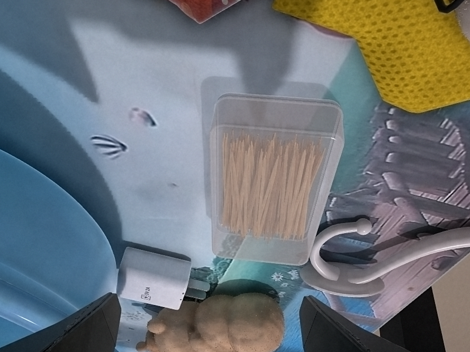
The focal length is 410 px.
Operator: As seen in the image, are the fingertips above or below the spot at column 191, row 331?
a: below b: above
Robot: b
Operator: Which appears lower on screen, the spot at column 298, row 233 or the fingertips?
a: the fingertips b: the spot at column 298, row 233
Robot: a
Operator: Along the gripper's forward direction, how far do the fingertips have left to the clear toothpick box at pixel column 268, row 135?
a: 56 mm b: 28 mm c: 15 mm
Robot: a
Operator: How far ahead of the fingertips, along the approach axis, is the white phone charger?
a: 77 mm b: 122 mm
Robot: a
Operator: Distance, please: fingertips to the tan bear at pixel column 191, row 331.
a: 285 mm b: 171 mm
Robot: b
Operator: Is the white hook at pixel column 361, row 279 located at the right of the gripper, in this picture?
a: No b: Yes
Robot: b
